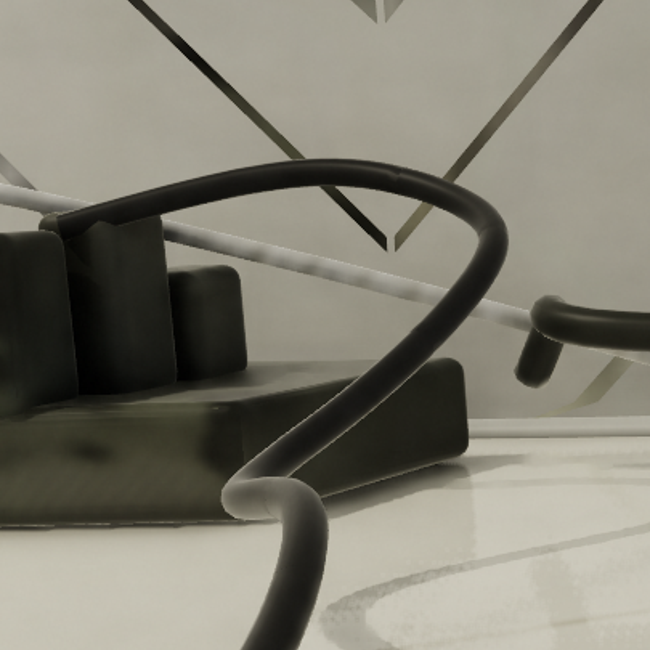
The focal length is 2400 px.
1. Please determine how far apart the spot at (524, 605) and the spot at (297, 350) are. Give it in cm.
26.5 cm.
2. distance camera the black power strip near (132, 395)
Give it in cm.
51.4 cm.
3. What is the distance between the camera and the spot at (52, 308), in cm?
50.8 cm.
